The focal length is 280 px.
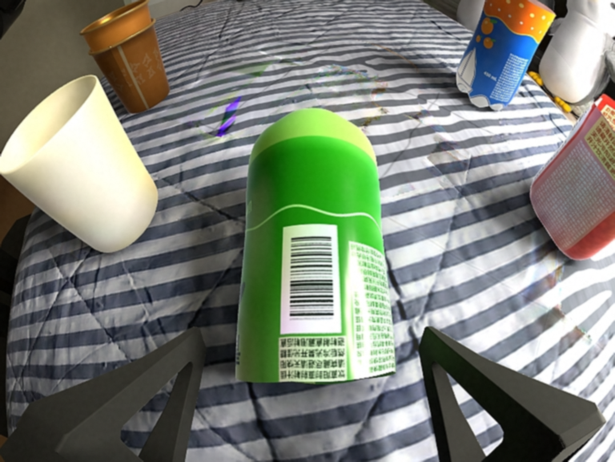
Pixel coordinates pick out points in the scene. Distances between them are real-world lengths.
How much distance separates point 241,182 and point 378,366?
0.473 feet

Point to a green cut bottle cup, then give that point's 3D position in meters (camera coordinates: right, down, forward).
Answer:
[315,227], at (0.003, -0.001, 0.094)

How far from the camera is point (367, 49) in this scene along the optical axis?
284mm

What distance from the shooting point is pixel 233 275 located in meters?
0.15

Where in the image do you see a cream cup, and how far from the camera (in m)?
(113, 187), 0.125 m

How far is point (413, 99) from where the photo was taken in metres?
0.23

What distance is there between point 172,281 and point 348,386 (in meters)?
0.11

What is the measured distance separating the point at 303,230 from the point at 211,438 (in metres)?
0.11

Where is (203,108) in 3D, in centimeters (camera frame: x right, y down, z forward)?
(-9.4, -11.1, 22.8)

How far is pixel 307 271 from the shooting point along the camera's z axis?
8.7cm

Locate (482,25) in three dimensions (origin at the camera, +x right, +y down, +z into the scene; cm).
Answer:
(15.2, -17.9, 16.4)

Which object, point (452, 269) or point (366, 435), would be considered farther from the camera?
point (452, 269)

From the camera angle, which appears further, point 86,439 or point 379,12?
point 379,12

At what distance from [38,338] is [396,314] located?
24.9 centimetres

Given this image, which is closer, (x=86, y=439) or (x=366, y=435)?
(x=86, y=439)

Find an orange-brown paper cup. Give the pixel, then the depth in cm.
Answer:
(133, 60), 18.3 cm

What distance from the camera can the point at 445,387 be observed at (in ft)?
0.28

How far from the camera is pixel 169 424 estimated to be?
0.252 feet

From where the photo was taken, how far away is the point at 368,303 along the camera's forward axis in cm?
8.6

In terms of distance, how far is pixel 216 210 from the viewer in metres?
0.17
